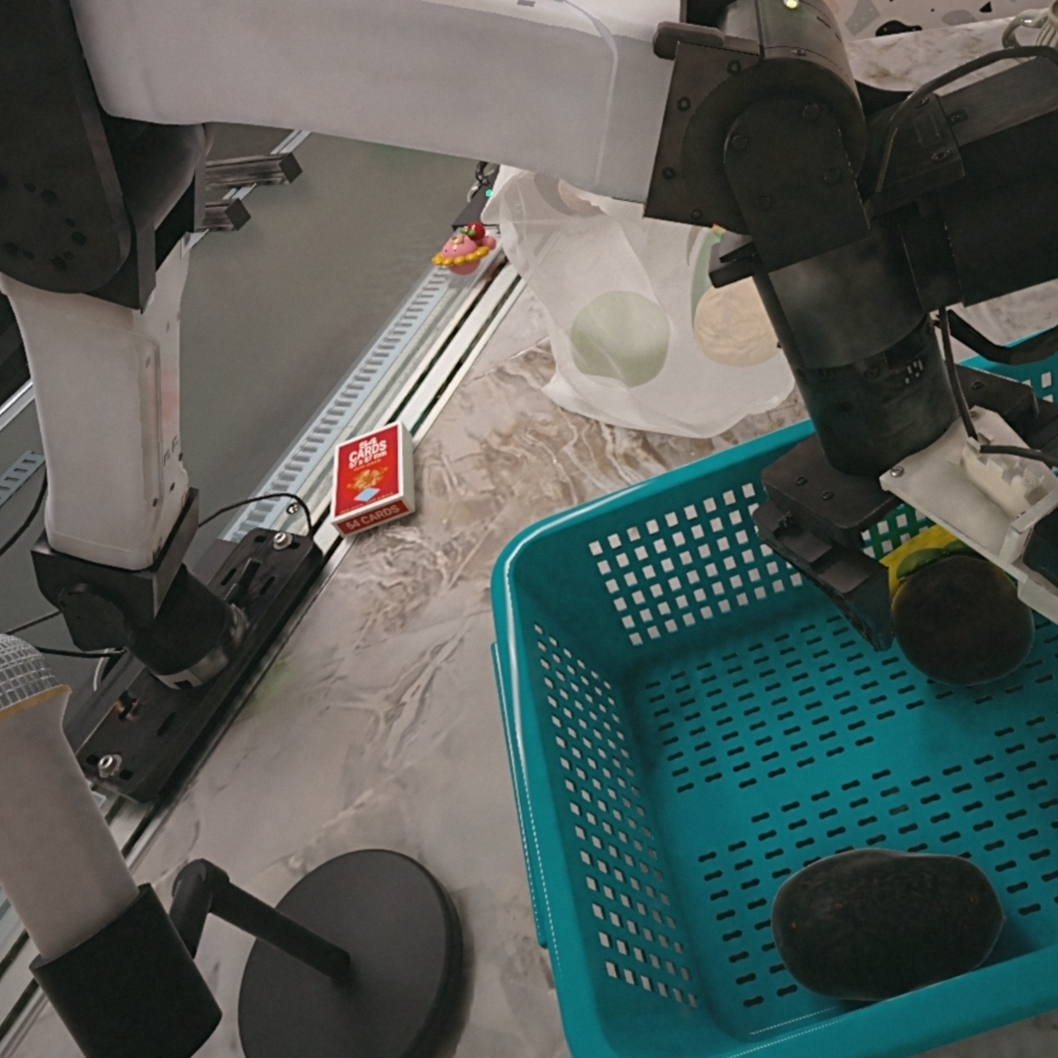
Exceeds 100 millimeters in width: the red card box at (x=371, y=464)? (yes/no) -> No.
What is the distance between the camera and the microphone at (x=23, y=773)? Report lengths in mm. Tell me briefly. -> It's 274 millimeters away.
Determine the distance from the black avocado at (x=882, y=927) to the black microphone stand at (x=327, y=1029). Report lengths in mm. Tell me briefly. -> Around 256 millimeters, point to point.
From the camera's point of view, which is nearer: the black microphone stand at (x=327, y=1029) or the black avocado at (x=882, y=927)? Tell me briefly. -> It looks like the black avocado is nearer.
